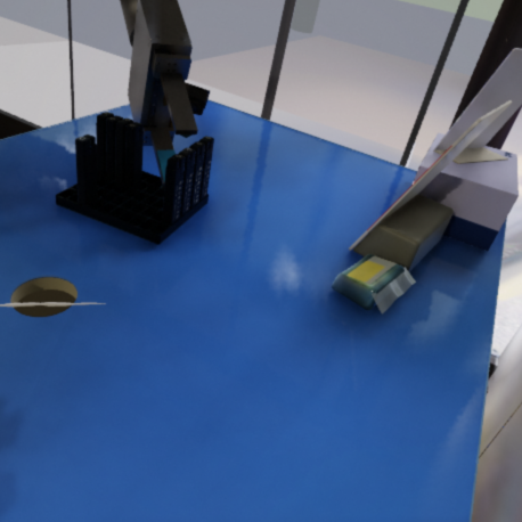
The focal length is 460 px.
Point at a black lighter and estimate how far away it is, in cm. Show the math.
Pixel: (111, 135)
Edge pixels: (107, 175), (114, 116)
Span in the image = sqrt((114 - 107)^2 + (175 - 116)^2) = 59 px
Physical span: about 6.8 cm
Depth = focal length * physical span / span in the image = 460 * 6.8 / 59 = 53.0 cm
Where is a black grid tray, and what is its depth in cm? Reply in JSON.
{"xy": [125, 217], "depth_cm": 47.3}
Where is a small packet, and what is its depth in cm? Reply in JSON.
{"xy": [366, 283], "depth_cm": 41.4}
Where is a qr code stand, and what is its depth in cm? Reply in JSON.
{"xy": [396, 238], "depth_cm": 46.1}
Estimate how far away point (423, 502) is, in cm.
28.1
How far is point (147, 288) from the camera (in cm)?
39.9
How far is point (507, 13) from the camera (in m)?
1.190
